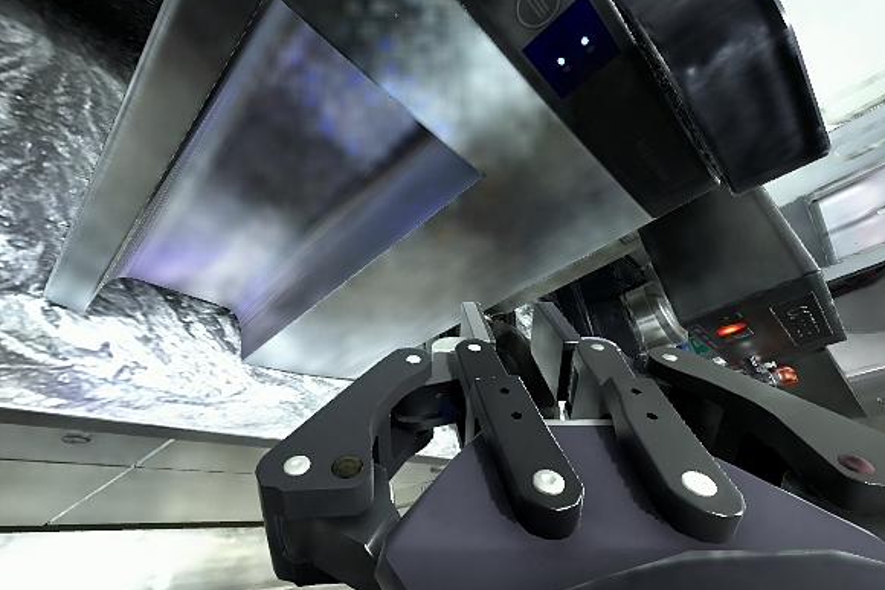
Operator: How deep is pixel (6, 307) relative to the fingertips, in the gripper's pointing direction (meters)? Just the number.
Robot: 0.142
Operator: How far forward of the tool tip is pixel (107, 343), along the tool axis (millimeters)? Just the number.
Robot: 165
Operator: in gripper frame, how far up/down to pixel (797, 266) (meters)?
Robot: 0.030 down
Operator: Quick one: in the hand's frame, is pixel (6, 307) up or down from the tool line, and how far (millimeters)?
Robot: 51 down
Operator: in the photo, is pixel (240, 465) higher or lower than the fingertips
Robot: Lower
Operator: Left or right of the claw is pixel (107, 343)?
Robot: left
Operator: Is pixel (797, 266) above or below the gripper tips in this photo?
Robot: Above
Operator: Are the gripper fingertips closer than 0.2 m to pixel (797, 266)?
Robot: Nope
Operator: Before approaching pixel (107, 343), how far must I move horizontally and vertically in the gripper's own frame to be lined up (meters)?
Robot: 0.298 left / 0.093 down
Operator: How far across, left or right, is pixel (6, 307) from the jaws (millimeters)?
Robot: 349 left
